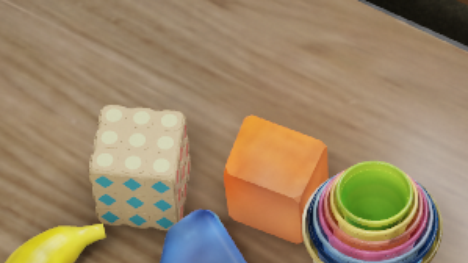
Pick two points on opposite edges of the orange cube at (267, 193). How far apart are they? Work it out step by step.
Physical size ≈ 7.2 cm
Edges: (254, 228), (293, 130)
Size in pixels = sqrt((293 - 254)^2 + (228 - 130)^2) = 105 px
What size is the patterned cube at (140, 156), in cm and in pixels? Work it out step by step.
Physical size ≈ 8.0 cm
Edges: (134, 226), (145, 108)
Size in pixels = sqrt((145 - 134)^2 + (226 - 108)^2) = 119 px
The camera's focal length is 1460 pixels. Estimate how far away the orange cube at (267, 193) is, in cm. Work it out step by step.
Depth = focal length * physical size / size in pixels = 1460 * 7.2 / 105 = 100.1 cm
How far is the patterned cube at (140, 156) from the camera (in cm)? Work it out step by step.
Depth = focal length * physical size / size in pixels = 1460 * 8.0 / 119 = 98.2 cm
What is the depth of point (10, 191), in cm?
100.4
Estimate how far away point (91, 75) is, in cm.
105.7
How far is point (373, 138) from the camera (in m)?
1.021
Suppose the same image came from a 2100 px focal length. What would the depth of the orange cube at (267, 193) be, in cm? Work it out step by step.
Depth = focal length * physical size / size in pixels = 2100 * 7.2 / 105 = 144.0 cm
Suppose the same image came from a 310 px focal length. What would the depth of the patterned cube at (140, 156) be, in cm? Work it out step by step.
Depth = focal length * physical size / size in pixels = 310 * 8.0 / 119 = 20.8 cm
